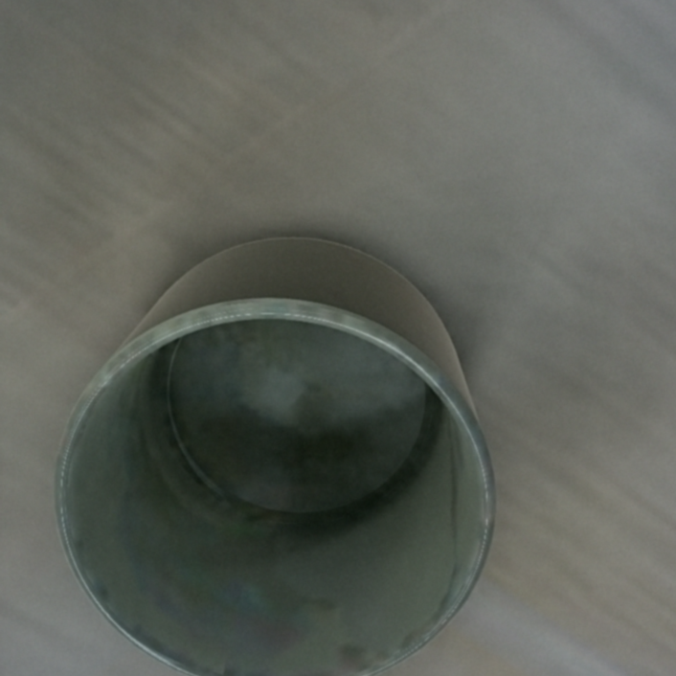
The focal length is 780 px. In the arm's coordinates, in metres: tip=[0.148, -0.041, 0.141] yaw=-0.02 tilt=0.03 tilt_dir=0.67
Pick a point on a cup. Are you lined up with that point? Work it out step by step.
Cup: pixel (280, 454)
Where the gripper would land: (350, 390)
Error right in the picture ≈ -0.013 m
Error up in the picture ≈ -0.011 m
Picture right, in the arm's axes = (cos(yaw), sin(yaw)) = (cos(-0.02), sin(-0.02)) = (1.000, -0.020)
Picture up, in the arm's axes = (-sin(yaw), cos(yaw)) = (0.020, 1.000)
Move = error right × picture right + error up × picture up = -0.013 × (1.000, -0.020) + (-0.011) × (0.020, 1.000) = (-0.013, -0.011) m
New position = tip + move = (0.148, -0.041) + (-0.013, -0.011) = (0.135, -0.052) m
Length of the move = √((-0.013)² + (-0.011)²) = 0.017 m
Lined up (within 0.02 m)? 0.017 < 0.02, so yes
